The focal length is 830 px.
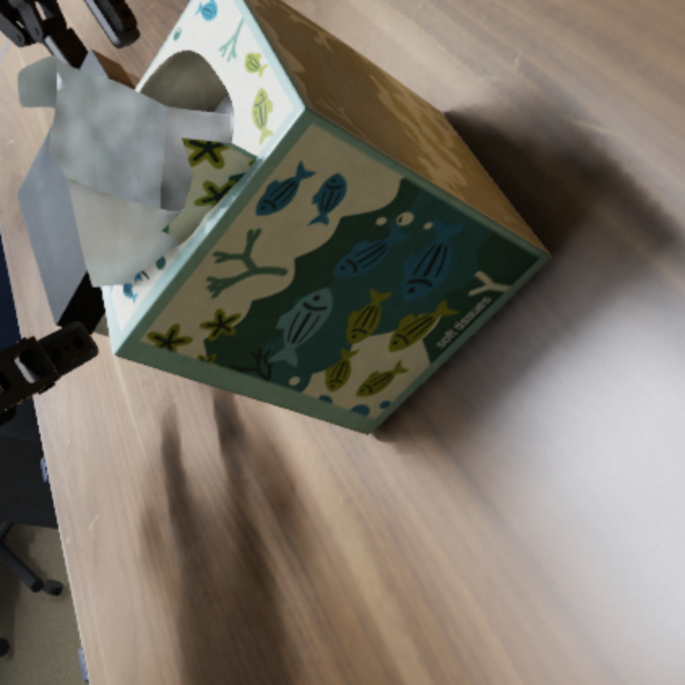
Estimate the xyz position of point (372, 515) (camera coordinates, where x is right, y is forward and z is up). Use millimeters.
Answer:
(13, 356, -75)

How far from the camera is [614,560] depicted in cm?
27.3

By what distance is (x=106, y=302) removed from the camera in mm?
302

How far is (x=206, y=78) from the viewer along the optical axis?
1.117 ft

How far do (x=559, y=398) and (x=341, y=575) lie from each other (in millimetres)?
126

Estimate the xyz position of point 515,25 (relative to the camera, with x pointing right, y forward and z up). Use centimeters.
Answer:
(7.6, 37.5, 14.0)

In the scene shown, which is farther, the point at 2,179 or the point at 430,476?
the point at 2,179

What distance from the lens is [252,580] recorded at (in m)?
0.402

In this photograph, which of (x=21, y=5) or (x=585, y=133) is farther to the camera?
(x=21, y=5)

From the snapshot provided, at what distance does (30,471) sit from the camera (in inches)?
39.81

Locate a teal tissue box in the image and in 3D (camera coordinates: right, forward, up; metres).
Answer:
[280, 258], at (-0.022, 0.283, 0.028)

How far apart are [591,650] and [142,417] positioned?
334mm

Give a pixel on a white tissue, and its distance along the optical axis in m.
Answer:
(125, 168), 0.304 m

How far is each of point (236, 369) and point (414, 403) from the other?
85mm

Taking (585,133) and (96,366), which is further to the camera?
(96,366)

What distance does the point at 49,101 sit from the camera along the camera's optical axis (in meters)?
0.308

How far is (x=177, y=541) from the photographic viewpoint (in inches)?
18.03

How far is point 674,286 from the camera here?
0.935 feet

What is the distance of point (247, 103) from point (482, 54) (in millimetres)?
161
